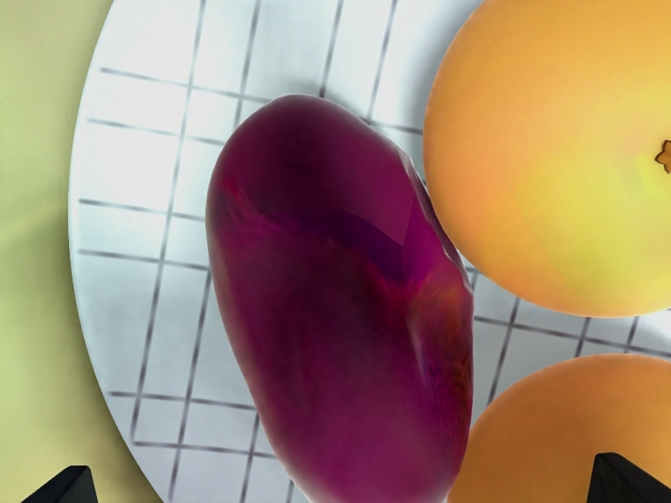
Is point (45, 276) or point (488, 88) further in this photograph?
point (45, 276)

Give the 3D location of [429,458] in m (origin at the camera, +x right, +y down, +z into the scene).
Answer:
(0.019, 0.041, 0.147)

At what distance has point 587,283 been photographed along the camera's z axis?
0.454 ft

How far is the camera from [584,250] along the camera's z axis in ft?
0.44

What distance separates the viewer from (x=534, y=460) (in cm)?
15.0

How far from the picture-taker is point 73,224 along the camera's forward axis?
0.593ft

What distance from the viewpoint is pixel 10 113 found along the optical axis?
18.6cm

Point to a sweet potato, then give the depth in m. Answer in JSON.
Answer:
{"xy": [326, 292], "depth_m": 0.135}

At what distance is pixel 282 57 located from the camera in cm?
18.0

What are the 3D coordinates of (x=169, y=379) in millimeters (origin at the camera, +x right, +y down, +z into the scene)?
(-43, 34, 195)

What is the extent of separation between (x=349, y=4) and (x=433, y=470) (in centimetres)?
10.8

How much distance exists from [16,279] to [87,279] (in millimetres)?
25

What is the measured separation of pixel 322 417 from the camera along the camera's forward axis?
0.456 ft

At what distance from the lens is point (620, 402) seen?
0.15 meters

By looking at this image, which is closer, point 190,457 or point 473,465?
point 473,465

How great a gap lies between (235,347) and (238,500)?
69 mm

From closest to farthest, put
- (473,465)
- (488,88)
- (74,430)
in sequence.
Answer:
(488,88), (473,465), (74,430)

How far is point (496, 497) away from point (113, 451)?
10.9 centimetres
